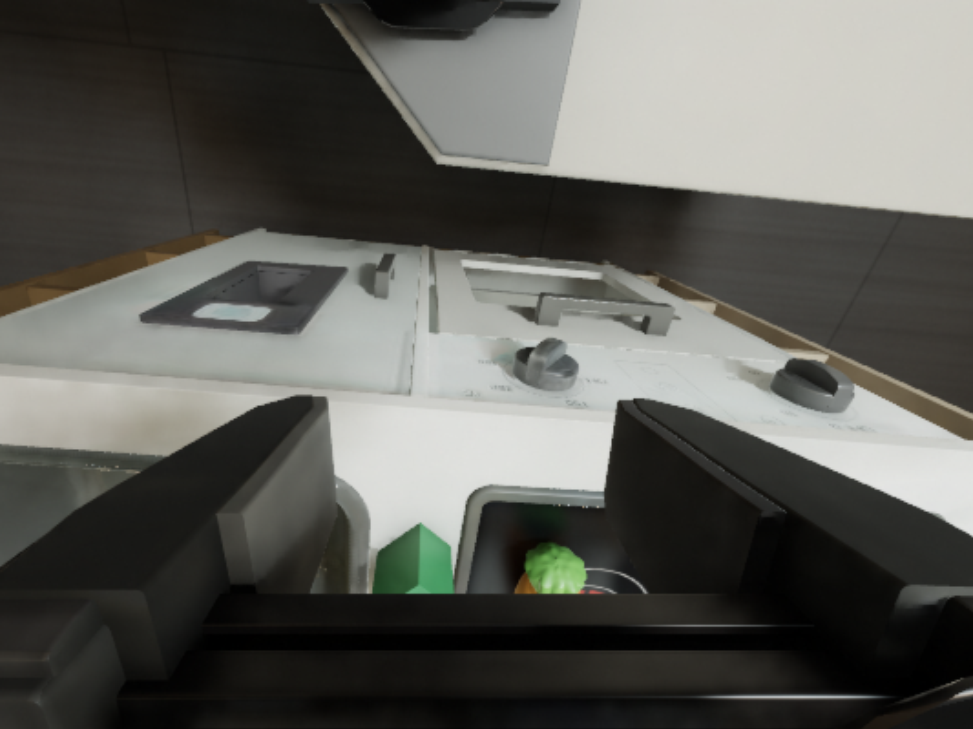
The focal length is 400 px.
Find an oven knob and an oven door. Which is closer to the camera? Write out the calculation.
Oven knob: at (546, 371), depth ≈ 23.9 cm
Oven door: at (650, 320), depth ≈ 35.5 cm
Compare the depths: 23.9 < 35.5
Answer: oven knob
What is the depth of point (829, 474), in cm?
4.7
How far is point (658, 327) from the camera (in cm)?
35.8
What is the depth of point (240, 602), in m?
0.04
